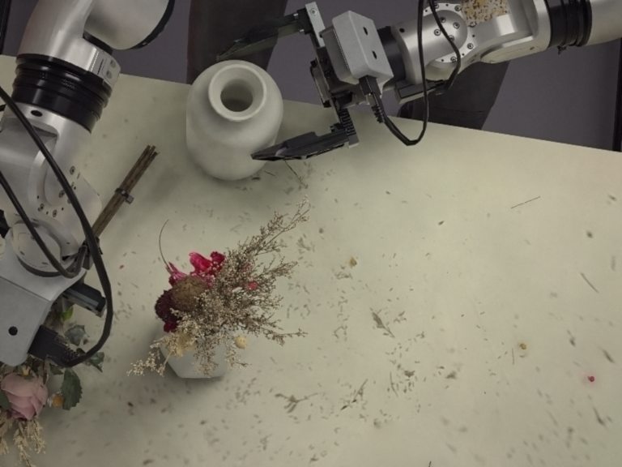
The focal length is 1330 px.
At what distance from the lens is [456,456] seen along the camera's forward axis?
3.668 feet

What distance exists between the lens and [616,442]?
1.134 m

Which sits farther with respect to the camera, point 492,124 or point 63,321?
point 492,124

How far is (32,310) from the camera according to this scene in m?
0.959

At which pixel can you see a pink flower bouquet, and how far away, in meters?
(16, 386), 1.048 meters

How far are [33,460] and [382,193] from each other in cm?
37.0

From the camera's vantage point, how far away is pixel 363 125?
1165 millimetres

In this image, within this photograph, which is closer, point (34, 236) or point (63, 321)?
point (34, 236)

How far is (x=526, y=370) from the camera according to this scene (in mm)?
1138

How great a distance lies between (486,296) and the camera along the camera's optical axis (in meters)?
1.147

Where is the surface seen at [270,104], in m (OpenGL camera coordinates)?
(-0.032, 0.101, -1.041)

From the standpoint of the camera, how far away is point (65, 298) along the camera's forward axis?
1.007 meters

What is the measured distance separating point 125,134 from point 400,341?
29.5 cm

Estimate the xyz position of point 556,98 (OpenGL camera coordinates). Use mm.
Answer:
(376, 206, -2026)

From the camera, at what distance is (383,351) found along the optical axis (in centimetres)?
112.9

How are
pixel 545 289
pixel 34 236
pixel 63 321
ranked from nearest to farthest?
pixel 34 236 → pixel 63 321 → pixel 545 289

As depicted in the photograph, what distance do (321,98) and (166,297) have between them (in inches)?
10.05

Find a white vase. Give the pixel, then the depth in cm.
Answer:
(244,94), 113.0 cm

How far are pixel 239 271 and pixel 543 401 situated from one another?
368 mm
